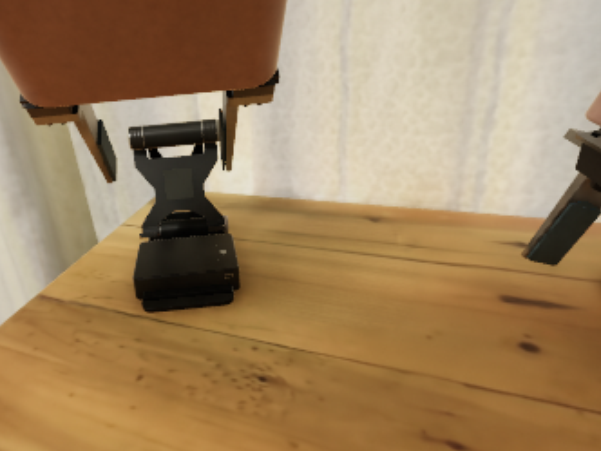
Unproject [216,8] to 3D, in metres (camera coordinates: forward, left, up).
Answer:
(0.185, 0.039, 0.095)

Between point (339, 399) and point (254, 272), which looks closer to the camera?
point (339, 399)

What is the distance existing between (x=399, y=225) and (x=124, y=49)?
36.7 centimetres

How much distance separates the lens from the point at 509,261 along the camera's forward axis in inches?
17.08

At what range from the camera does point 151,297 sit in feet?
1.14

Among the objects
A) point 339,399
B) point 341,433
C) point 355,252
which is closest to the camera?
point 341,433

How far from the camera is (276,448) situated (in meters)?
0.24

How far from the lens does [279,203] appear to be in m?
0.54

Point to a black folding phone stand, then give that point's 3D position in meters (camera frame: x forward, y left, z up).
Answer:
(165, 268), at (0.363, 0.125, -0.040)

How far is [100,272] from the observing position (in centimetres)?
39.1

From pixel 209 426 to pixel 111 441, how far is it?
0.197ft

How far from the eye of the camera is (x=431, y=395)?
286 mm

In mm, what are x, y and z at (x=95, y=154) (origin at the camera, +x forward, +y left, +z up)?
(260, 138, 47)

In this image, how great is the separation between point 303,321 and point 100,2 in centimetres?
25.9

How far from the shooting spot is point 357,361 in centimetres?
30.7

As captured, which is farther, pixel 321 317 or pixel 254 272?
pixel 254 272

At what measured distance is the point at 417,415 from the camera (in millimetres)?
271

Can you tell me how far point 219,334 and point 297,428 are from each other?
99 millimetres
